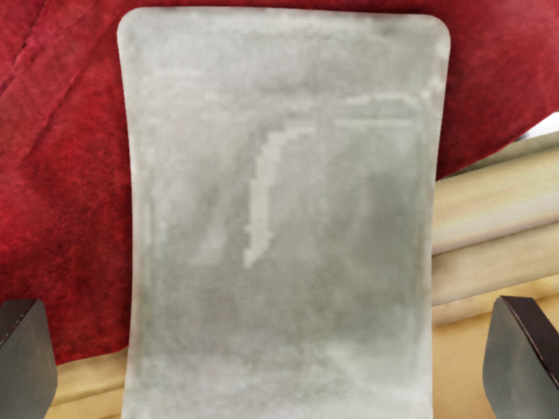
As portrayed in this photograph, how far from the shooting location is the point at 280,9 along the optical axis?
0.12 m

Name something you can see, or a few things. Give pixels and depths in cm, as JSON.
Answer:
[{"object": "whitish rectangular block", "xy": [298, 195], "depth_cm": 11.8}]

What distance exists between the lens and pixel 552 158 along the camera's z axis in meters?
0.18

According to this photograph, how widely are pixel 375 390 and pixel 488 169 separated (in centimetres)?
8.9

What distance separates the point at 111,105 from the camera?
13.3 centimetres

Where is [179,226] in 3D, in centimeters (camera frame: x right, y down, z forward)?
(-2.1, 0.4, 11.9)

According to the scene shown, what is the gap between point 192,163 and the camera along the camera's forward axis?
11.7 cm

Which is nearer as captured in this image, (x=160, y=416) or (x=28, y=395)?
(x=28, y=395)

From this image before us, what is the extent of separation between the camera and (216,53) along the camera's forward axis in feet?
0.38

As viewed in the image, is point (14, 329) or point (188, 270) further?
point (188, 270)

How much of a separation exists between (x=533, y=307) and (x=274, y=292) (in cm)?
5.0

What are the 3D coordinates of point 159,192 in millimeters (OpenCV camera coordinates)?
(-25, -4, 119)

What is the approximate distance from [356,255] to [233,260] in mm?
26

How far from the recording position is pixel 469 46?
0.14m

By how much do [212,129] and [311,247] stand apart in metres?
0.03

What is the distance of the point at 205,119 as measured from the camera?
0.380 feet

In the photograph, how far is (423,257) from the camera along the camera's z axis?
0.12 meters

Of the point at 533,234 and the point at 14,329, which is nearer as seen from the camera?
the point at 14,329
